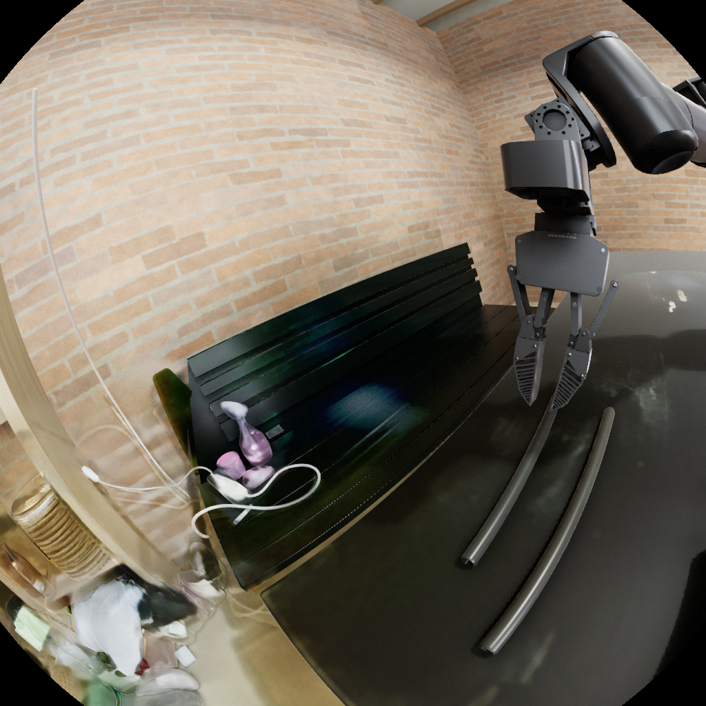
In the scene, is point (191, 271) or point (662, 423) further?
point (191, 271)

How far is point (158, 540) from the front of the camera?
0.837 meters

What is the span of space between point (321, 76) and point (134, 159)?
3.367ft

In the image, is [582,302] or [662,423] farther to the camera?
[582,302]

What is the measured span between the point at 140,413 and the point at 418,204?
172.1 cm

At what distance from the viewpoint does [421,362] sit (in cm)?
119.5

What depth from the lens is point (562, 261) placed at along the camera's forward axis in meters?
0.194

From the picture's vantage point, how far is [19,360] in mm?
473

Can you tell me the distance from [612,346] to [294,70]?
163.1 cm

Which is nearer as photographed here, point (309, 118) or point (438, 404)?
point (438, 404)

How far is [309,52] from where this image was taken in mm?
1022

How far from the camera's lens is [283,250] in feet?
3.651

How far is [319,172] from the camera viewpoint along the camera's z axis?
1176mm

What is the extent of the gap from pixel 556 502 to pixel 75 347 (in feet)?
3.678

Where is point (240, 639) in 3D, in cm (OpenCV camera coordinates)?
(-36.4, 93.1, 63.3)

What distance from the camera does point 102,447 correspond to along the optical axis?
722mm

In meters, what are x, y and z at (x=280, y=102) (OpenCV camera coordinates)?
(-0.315, -1.094, 0.995)
